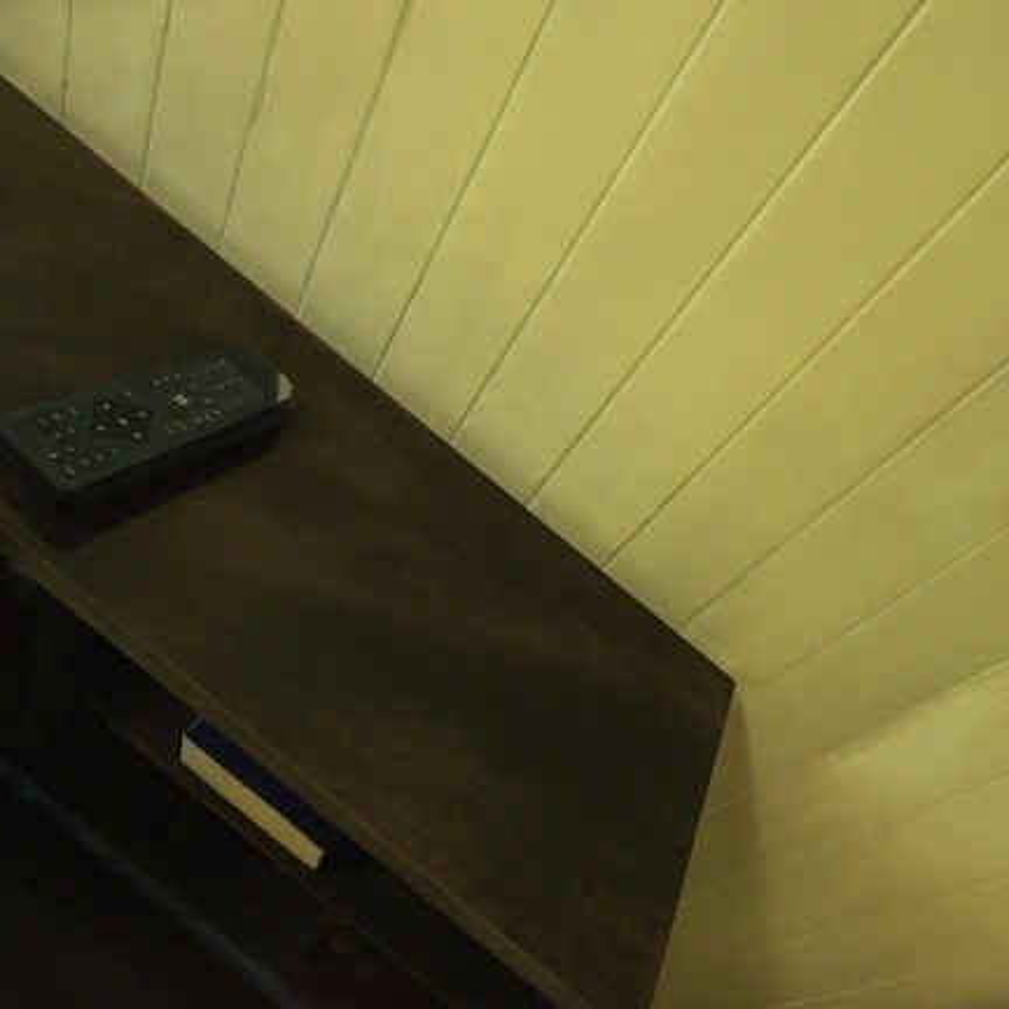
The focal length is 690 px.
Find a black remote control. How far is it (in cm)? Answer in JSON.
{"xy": [134, 440], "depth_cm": 36.9}
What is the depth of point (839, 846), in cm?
63.1
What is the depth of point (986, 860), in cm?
57.3
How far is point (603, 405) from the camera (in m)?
0.51
